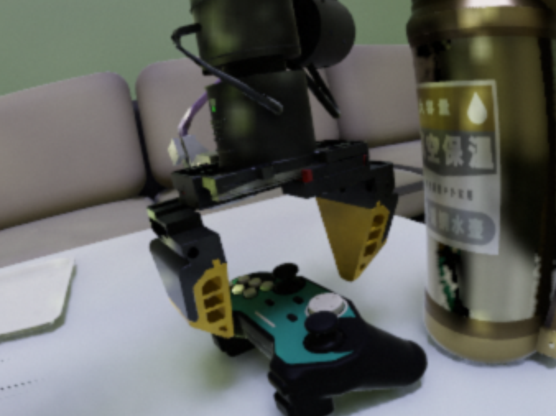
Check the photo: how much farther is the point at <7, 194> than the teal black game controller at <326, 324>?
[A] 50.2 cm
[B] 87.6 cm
[B]
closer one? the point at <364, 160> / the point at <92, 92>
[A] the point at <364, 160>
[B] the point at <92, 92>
[A]
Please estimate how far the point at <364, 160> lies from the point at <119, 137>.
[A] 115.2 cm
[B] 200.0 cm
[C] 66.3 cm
[A]
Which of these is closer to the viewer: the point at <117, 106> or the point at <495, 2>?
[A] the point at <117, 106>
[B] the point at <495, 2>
[B]
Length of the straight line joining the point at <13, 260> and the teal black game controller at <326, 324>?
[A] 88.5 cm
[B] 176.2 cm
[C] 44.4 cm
[A]
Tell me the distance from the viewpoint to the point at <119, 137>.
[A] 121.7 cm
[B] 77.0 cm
[A]
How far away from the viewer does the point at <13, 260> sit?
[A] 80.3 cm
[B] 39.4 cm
[A]
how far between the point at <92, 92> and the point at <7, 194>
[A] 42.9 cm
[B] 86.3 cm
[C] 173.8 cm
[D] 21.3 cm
[A]
